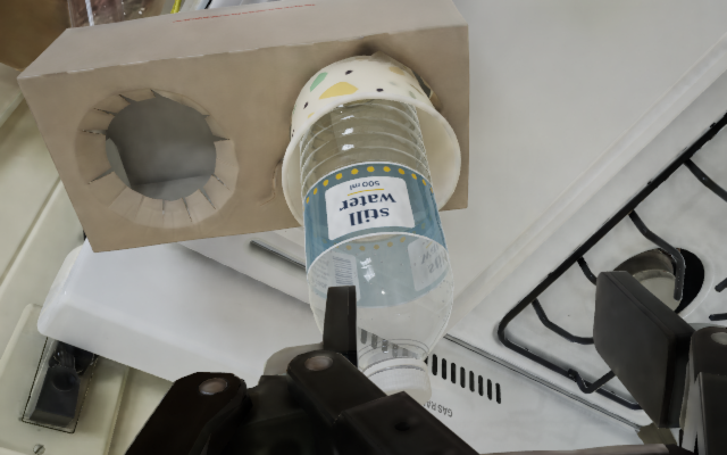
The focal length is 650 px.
The estimated width of the plug seen at (53, 397) is 23 mm.
The maximum extent of the plug seen at (53, 397) is roughly 46 mm.
From the look of it, the burner grate seen at (571, 258) is 560 mm from the camera.
Seen from the camera, the plug seen at (53, 397) lies at a depth of 401 mm.
The straight-line distance between the plug seen at (53, 397) and the burner grate seen at (571, 258) is 410 mm.
